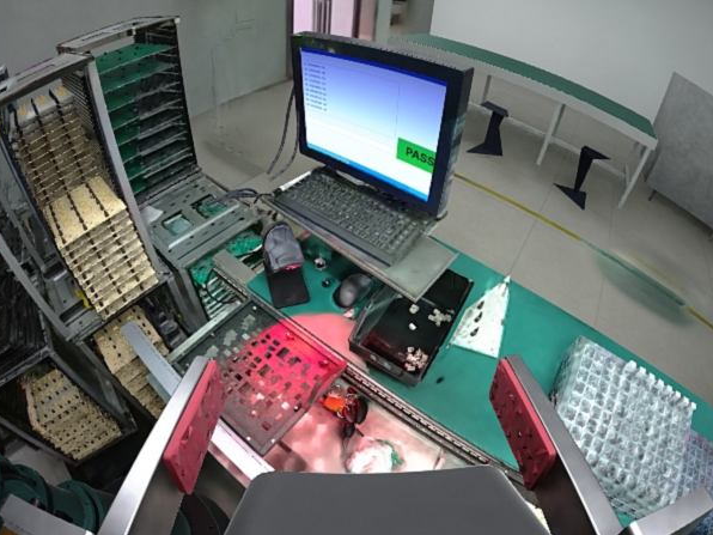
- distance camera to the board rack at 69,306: 28 inches.
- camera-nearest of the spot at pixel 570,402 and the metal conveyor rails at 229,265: The spot at pixel 570,402.
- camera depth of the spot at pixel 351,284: 30 inches.
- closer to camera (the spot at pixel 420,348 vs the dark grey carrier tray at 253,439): The dark grey carrier tray at 253,439.
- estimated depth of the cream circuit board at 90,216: 23 inches.
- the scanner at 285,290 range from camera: 30 inches.
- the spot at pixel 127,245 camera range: 27 inches.
